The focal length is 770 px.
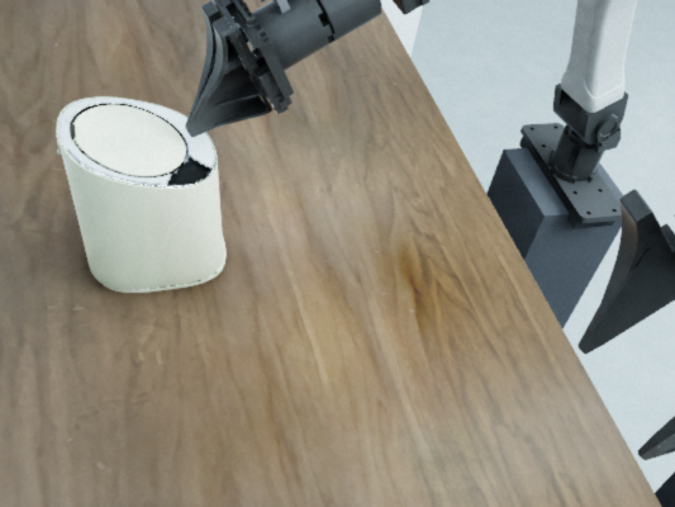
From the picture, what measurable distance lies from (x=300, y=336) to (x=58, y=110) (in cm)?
43.3

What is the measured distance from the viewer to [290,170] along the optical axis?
923 millimetres

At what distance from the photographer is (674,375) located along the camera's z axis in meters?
1.766

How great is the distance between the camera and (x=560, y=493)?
0.679 m

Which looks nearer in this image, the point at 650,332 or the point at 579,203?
the point at 579,203

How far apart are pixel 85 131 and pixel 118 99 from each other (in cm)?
6.5

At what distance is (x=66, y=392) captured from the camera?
68.0cm

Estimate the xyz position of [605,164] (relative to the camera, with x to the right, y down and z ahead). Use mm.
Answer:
(796, -265, 2285)

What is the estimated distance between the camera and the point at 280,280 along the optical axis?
2.634 ft

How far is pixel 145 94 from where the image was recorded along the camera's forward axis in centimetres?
98.4

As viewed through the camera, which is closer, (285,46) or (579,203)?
(285,46)

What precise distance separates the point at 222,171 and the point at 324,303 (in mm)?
222

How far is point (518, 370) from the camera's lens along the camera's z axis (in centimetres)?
76.6

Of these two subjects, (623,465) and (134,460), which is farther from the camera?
(623,465)

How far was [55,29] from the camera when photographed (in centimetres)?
105.2

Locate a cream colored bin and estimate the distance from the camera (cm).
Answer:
[129, 137], 70.9 cm

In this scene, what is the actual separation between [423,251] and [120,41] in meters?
0.522

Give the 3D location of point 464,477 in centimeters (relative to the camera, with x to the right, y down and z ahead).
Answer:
(11.1, 19.6, 67.7)
